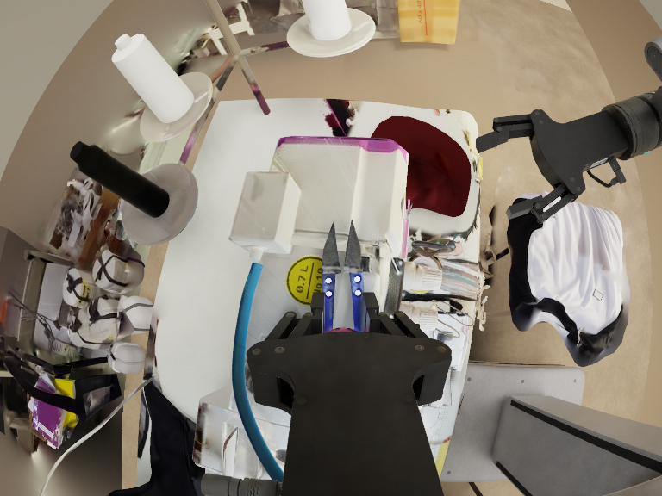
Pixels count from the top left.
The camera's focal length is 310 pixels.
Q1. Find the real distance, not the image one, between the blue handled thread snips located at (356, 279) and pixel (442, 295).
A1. Pixel (442, 295) lies at a distance from the blue handled thread snips located at (356, 279) of about 288 mm.

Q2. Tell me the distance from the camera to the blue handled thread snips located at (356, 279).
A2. In camera coordinates, the blue handled thread snips located at (356, 279) have a depth of 193 mm.

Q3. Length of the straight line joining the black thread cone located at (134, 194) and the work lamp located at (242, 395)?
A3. The black thread cone located at (134, 194) and the work lamp located at (242, 395) are 258 mm apart.

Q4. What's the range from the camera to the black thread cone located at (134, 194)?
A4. The black thread cone located at (134, 194) sits 293 mm from the camera.

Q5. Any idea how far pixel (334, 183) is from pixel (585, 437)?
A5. The straight-line distance between pixel (334, 183) and pixel (585, 437) is 621 mm.

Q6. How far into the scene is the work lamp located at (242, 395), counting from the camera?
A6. The work lamp located at (242, 395) is at a depth of 161 mm.

